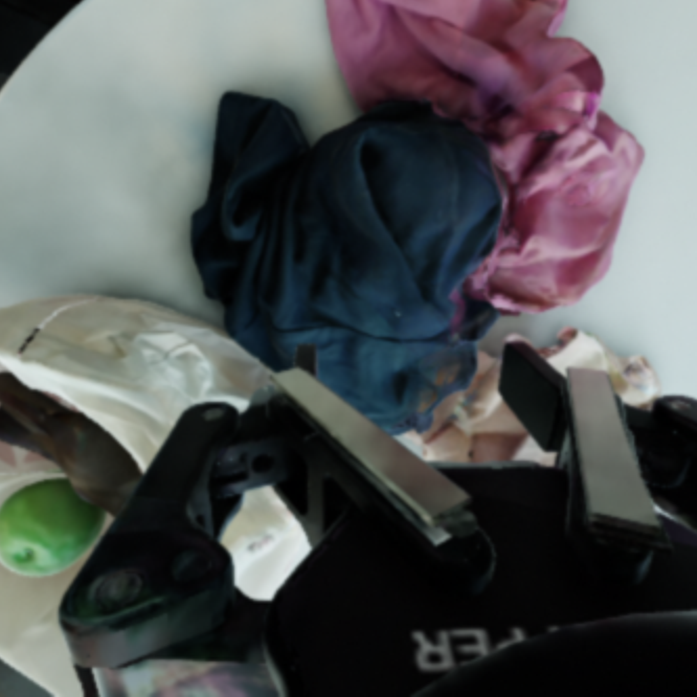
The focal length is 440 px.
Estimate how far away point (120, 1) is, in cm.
29.1
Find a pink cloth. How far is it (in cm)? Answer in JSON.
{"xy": [446, 28], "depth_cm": 28.3}
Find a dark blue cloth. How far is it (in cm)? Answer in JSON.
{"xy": [291, 264], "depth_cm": 29.5}
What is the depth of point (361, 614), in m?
0.064
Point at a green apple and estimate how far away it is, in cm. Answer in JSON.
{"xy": [40, 509], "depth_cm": 34.7}
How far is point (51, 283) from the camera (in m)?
0.351
